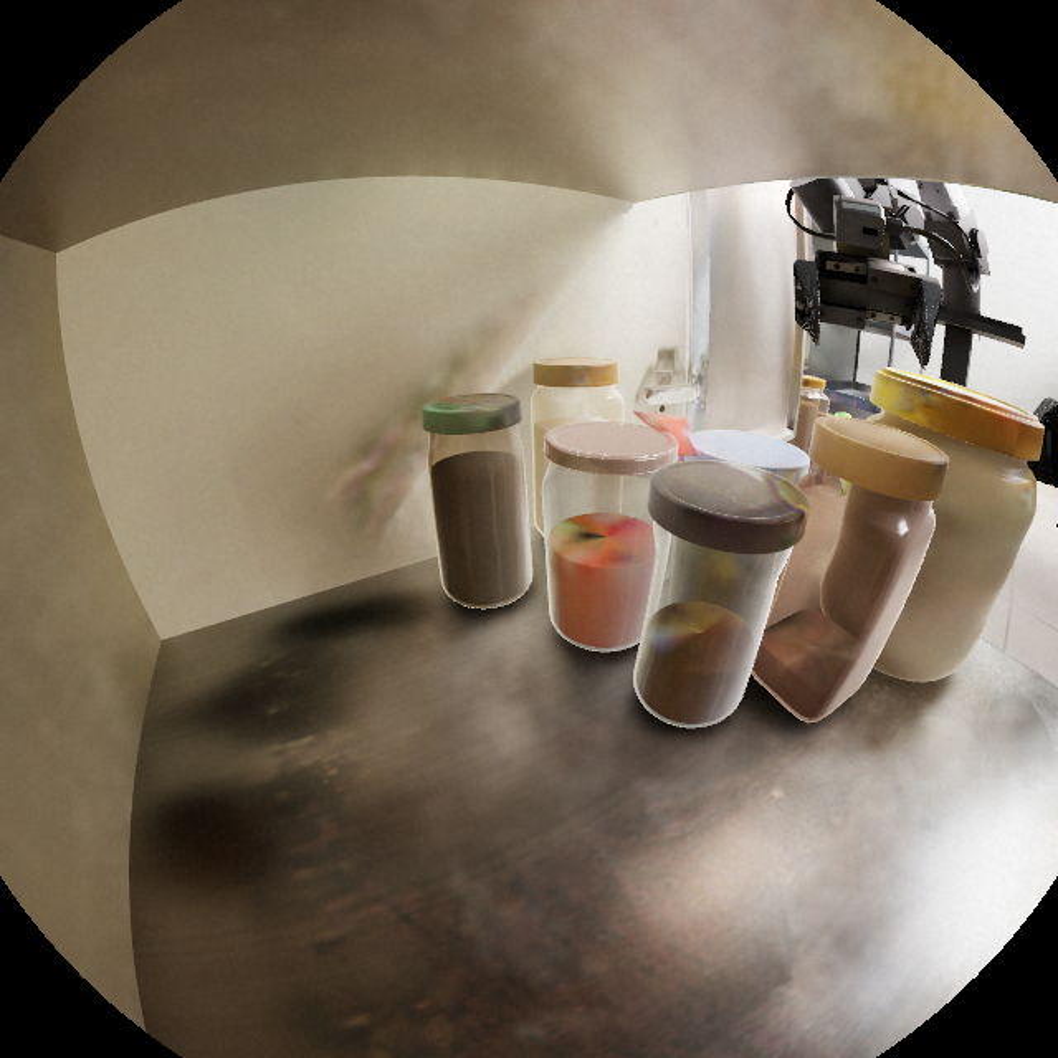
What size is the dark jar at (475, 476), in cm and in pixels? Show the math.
Physical size ≈ 13.3 cm
Edge pixels: (470, 393), (484, 608)
Size in the image = √((484 - 470)² + (608 - 393)²) = 215 px
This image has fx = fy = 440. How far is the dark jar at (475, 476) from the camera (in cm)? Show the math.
Distance = focal length × physical size / size in the image = 440 × 13.3 / 215 = 27.2 cm
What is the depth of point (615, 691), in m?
0.214
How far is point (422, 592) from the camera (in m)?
0.300
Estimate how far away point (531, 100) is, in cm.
12.8
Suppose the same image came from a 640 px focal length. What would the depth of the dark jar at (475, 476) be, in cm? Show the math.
Distance = focal length × physical size / size in the image = 640 × 13.3 / 215 = 39.6 cm
